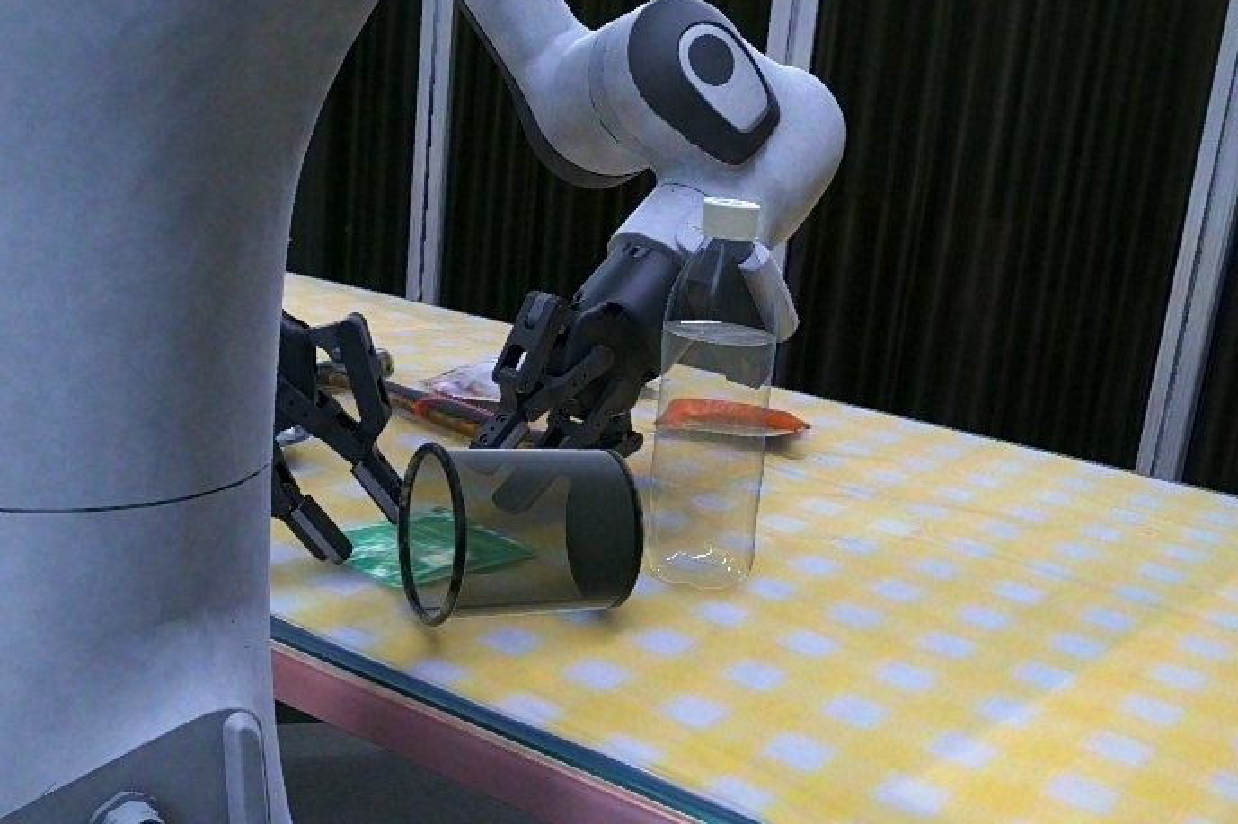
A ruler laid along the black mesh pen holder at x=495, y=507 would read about 12.8 centimeters.
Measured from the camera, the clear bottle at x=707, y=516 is 73.1 centimeters away.
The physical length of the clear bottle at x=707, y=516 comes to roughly 18.8 centimeters.
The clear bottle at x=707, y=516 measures 5.9 centimeters across.
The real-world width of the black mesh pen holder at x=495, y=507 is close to 8.0 centimeters.
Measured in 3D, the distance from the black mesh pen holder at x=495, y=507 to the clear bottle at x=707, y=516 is 13.8 centimeters.
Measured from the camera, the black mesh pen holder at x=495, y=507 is 63.6 centimeters away.
